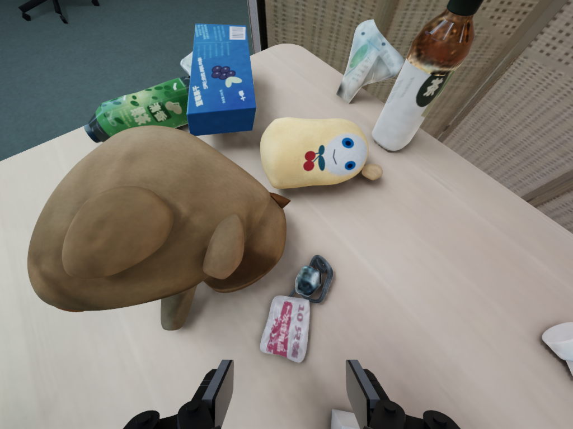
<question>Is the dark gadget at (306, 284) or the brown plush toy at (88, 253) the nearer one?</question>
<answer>The brown plush toy</answer>
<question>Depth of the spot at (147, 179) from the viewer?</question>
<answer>Around 16.5 centimetres</answer>
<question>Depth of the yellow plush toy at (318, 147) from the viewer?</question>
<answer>Around 30.2 centimetres</answer>
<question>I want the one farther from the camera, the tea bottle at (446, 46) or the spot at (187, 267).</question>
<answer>The tea bottle at (446, 46)</answer>
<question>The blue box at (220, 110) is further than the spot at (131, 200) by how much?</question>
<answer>Around 16.9 centimetres</answer>
